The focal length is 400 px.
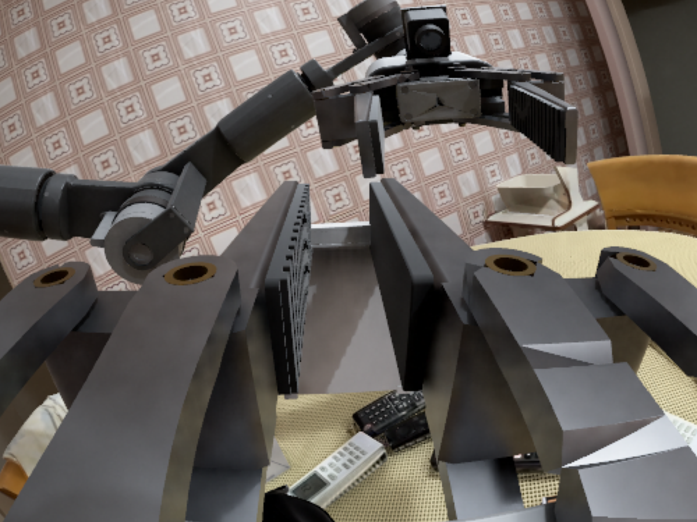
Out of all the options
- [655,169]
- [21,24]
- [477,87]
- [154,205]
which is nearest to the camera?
[477,87]

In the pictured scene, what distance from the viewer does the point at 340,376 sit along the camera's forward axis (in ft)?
0.42

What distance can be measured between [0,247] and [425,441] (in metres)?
1.56

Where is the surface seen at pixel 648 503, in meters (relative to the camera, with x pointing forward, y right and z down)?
(0.014, 0.016, 0.012)

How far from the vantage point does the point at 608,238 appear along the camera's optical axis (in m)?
0.75

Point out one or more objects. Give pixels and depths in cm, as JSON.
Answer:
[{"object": "slim black remote", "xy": [418, 432], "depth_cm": 43.5}, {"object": "white remote", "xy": [340, 469], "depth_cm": 41.2}]

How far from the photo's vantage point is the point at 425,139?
1.66m

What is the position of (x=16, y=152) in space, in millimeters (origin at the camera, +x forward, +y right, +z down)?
(1088, -1206, -409)

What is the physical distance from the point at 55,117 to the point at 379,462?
1.50 metres

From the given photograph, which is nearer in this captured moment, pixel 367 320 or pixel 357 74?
pixel 367 320

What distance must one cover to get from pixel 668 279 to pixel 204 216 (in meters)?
1.47

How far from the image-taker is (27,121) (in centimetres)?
108.7

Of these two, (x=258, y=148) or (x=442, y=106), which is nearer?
(x=442, y=106)

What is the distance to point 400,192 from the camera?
9.4cm

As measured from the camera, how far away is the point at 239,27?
4.320 ft

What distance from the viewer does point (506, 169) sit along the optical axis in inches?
72.19

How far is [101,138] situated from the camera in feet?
3.97

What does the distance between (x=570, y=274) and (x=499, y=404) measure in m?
0.75
